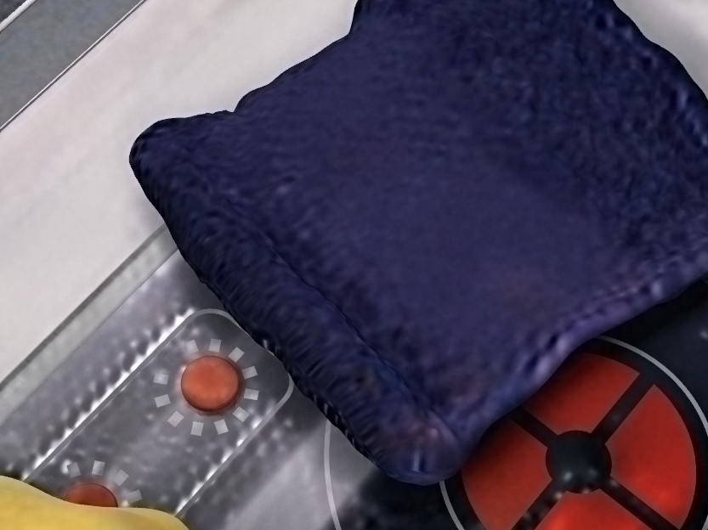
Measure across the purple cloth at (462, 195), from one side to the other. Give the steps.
Physical size ≈ 8.9 cm
Edges: (342, 37), (578, 347)
Size in the image = √((578 − 342)² + (347 − 37)²) = 390 px
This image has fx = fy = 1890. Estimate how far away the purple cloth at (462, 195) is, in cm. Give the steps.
Distance = focal length × physical size ÷ size in the image = 1890 × 8.9 ÷ 390 = 43.1 cm
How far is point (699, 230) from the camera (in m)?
0.415
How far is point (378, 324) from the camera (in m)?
0.387
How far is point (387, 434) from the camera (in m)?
0.374
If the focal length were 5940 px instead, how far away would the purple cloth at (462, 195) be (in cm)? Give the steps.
Distance = focal length × physical size ÷ size in the image = 5940 × 8.9 ÷ 390 = 135.6 cm
